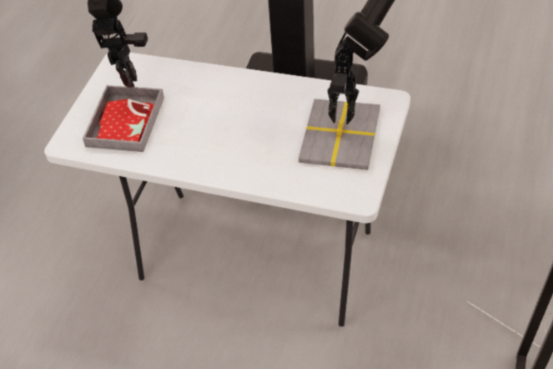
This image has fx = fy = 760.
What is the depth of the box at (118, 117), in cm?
279.9
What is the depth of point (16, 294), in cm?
332.1
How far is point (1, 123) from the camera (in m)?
4.02
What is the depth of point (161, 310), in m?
3.18
